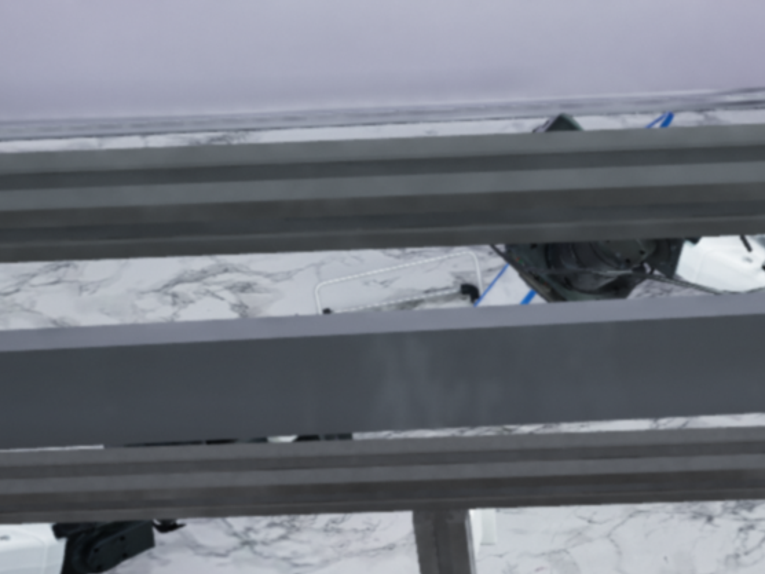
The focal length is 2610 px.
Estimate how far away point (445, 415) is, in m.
1.467
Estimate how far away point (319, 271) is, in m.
2.551
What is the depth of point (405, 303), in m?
2.521
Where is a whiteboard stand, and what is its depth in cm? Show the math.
Pixel: (467, 291)
Edges: (314, 287), (481, 275)
Size in pixels = √((481 − 314)² + (287 − 275)²) = 167 px
Physical size ≈ 15.4 cm
Distance = focal length × physical size ÷ size in pixels = 2610 × 15.4 ÷ 167 = 240.7 cm
